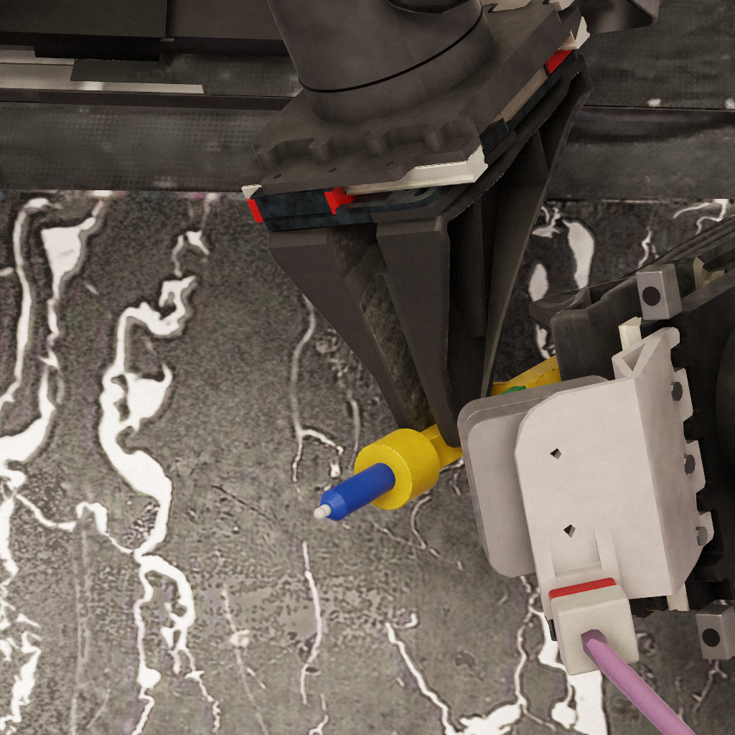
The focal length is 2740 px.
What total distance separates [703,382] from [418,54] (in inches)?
4.94

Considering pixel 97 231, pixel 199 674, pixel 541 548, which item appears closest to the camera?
pixel 541 548

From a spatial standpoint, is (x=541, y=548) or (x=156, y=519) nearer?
(x=541, y=548)

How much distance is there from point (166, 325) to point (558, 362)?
0.239 metres

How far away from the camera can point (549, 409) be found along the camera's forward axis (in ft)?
2.213

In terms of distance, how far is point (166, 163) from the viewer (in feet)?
3.198

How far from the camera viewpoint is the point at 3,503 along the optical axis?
3.008 ft

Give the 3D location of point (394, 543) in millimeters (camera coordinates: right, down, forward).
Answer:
(9, 59, 912)

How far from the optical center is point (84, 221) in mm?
955

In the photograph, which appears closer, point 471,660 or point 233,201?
point 471,660

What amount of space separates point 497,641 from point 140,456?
0.135 meters

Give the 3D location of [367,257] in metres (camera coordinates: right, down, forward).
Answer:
(0.000, -0.032, 0.793)

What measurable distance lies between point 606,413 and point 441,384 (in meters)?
0.118

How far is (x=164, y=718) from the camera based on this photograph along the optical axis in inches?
35.06

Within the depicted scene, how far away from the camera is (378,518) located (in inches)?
36.04

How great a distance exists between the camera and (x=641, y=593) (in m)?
0.686

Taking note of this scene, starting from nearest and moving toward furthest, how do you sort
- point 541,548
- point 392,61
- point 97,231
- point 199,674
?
1. point 541,548
2. point 392,61
3. point 199,674
4. point 97,231

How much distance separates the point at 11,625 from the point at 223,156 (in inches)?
7.43

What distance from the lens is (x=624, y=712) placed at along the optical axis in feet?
2.926

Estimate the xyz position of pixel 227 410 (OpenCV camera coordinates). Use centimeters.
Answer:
(-4.8, 1.5, 92.9)

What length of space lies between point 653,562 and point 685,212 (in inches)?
11.55

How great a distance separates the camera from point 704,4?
0.988 m

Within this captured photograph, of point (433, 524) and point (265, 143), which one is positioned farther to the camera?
point (433, 524)
